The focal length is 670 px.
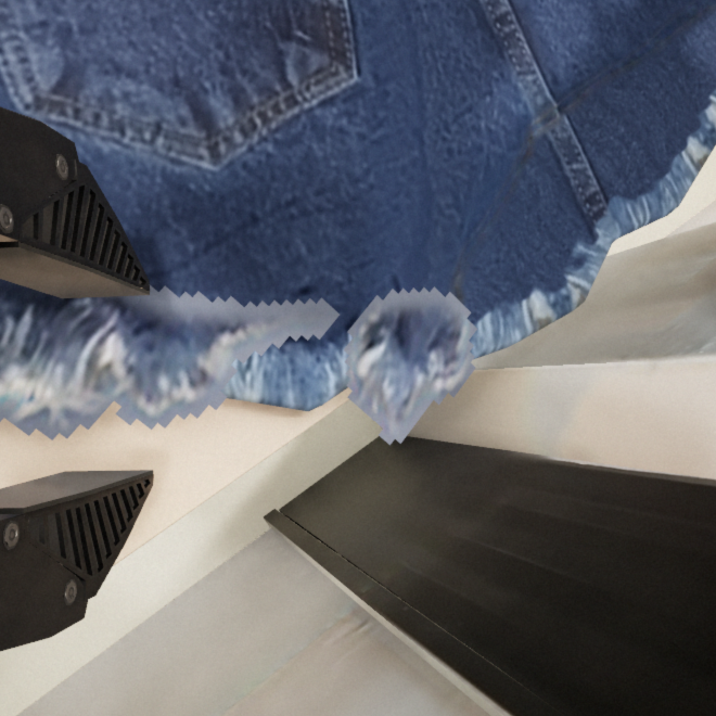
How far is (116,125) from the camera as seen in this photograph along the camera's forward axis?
0.22m

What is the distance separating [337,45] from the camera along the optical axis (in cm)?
24.7

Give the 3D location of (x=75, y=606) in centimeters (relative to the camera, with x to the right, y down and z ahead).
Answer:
(-6.4, 5.7, 15.0)

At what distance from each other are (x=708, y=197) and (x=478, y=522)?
1007 mm

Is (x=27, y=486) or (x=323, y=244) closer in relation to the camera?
(x=27, y=486)

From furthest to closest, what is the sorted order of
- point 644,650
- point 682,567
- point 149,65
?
point 682,567, point 644,650, point 149,65

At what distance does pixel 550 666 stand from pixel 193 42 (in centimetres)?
36.9

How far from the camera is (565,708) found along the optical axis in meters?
0.35

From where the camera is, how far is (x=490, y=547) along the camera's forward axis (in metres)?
0.55

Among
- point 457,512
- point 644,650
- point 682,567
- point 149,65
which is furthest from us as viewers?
point 457,512

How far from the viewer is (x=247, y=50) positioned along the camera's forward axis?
0.23 m

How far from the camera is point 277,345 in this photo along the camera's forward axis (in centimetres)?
23.3

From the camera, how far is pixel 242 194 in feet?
0.76

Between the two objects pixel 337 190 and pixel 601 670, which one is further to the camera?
pixel 601 670

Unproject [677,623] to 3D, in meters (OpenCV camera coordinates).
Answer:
(0.177, 0.147, 0.365)

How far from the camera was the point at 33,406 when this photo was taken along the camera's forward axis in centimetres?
20.6

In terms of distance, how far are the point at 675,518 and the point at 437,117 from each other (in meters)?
0.33

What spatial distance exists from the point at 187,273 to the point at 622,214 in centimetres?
18.2

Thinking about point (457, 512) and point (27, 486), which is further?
point (457, 512)

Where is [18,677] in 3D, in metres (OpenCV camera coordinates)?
(-0.448, 0.423, 0.866)

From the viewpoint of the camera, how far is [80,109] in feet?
0.71

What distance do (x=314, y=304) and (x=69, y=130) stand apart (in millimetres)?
95

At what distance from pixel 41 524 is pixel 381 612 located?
455 millimetres
